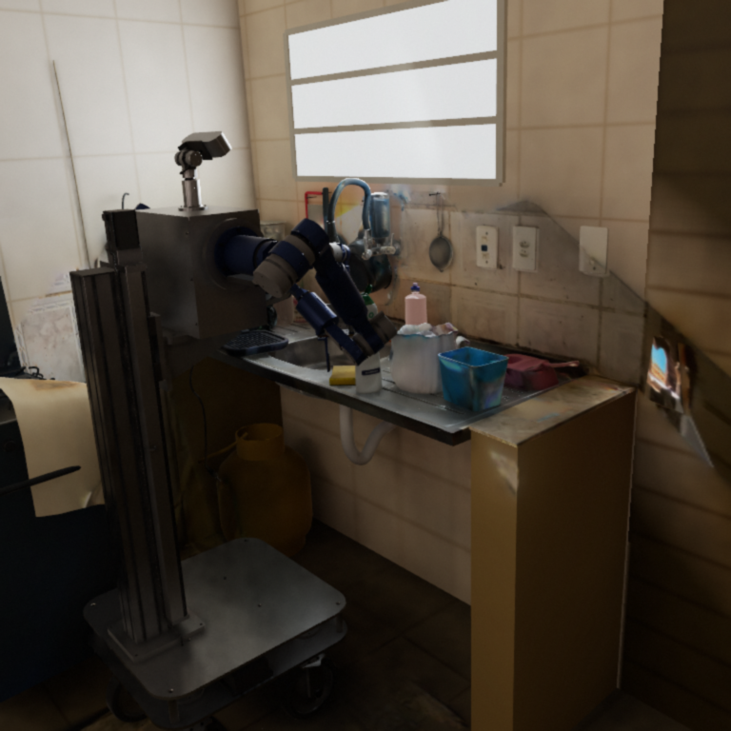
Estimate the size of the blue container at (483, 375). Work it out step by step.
True size ≈ 15.4 cm
Opposite edges: (440, 373), (503, 385)
Size in pixels = √((503 − 440)² + (385 − 373)²) = 64 px
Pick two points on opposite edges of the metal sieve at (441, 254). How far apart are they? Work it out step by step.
True size ≈ 9.9 cm
Opposite edges: (441, 236), (441, 269)
Size in pixels = 269 − 236 = 33 px
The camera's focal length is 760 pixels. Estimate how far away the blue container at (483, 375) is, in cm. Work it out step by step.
Depth = focal length × true size / size in pixels = 760 × 15.4 / 64 = 182.9 cm
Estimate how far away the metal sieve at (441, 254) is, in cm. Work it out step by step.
Depth = focal length × true size / size in pixels = 760 × 9.9 / 33 = 228.0 cm
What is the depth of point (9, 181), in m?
2.33
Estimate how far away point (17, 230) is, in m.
2.38
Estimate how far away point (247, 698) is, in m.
2.17
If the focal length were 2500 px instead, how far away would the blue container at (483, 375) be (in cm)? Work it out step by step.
Depth = focal length × true size / size in pixels = 2500 × 15.4 / 64 = 601.6 cm
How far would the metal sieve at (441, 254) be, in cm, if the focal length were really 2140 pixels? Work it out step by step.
Depth = focal length × true size / size in pixels = 2140 × 9.9 / 33 = 642.0 cm
